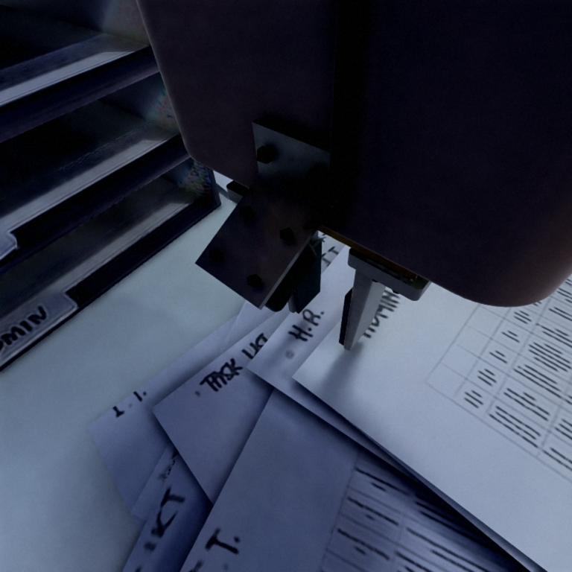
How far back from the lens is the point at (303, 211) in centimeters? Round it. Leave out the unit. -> 10
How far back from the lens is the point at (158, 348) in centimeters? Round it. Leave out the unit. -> 24
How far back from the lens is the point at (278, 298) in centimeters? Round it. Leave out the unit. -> 11
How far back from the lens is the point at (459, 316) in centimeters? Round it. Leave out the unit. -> 20
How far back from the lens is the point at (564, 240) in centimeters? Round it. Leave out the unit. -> 7
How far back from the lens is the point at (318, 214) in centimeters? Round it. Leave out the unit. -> 9
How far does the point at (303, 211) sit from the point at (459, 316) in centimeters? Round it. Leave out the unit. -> 15
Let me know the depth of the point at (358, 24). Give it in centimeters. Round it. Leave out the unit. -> 6
